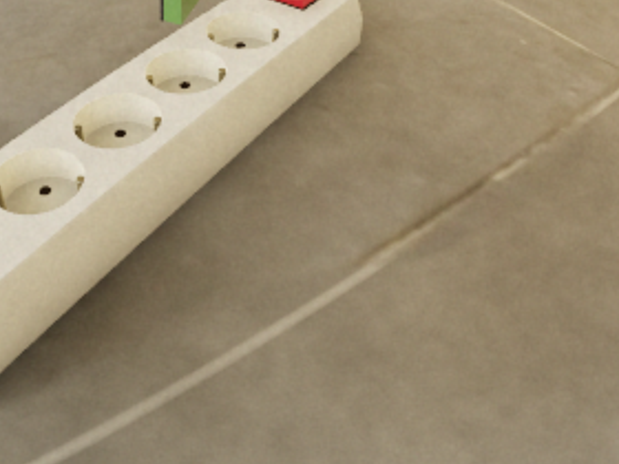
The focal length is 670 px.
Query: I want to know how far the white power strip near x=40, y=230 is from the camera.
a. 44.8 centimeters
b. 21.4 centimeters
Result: b
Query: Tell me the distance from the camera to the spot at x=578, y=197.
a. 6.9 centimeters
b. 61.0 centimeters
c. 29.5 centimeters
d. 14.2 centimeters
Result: c
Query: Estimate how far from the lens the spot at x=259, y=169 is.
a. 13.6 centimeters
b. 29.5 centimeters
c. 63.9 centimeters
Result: b
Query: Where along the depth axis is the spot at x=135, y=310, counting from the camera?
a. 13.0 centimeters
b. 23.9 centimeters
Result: b
